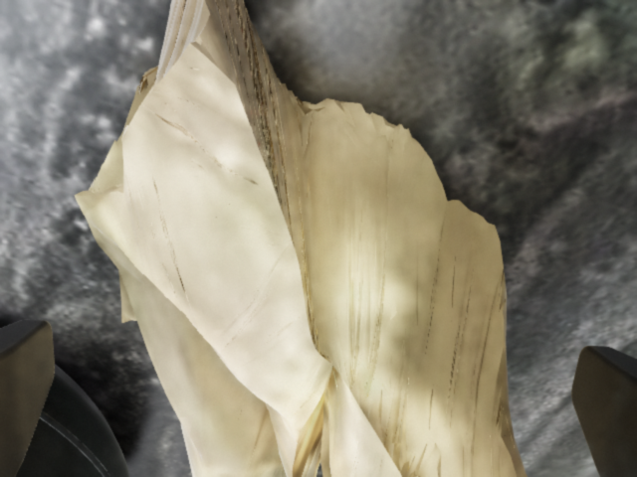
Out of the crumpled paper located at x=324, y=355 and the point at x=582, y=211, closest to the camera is the crumpled paper located at x=324, y=355.
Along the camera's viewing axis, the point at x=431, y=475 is 9.1 cm out.
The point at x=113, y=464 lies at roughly 16.2 cm from the camera.
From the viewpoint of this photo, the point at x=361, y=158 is 11.1 cm away.
